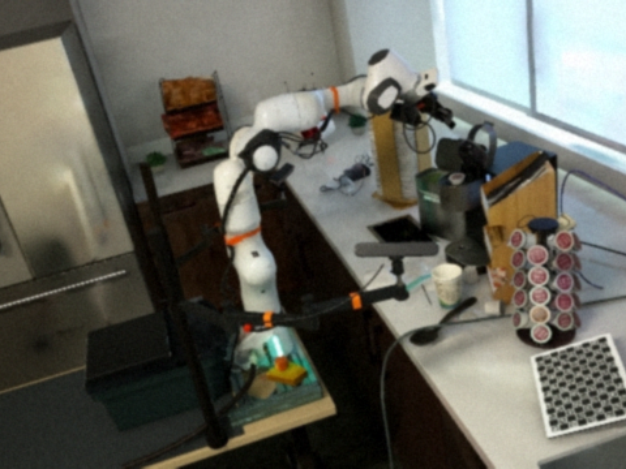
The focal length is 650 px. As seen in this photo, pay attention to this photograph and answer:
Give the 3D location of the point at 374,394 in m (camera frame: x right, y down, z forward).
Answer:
(0.247, 0.636, 2.613)

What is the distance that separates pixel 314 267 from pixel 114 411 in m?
1.529

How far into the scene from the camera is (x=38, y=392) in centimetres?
215.1

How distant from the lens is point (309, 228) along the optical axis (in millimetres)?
3051

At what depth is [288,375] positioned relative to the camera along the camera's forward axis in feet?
6.288

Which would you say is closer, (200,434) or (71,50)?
(200,434)

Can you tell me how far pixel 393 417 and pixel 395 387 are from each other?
238 mm

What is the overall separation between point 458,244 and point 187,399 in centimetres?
103.3

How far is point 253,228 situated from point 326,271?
106.1cm

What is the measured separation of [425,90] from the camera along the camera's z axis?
6.215 ft

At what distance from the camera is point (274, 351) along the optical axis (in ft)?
6.578

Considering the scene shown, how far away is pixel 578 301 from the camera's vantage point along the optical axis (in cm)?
171.9

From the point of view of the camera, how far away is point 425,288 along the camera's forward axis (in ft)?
6.915

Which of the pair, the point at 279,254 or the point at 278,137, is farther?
the point at 279,254

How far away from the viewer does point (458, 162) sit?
2342 mm

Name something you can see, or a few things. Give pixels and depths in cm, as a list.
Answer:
- storage tub (129, 412): 188.2 cm
- checkered calibration board (591, 382): 154.1 cm
- pod carousel (556, 328): 178.1 cm
- snack rack (191, 127): 365.8 cm

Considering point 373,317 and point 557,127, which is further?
point 557,127

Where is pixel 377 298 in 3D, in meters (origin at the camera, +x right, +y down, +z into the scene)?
(0.137, 0.137, 1.394)
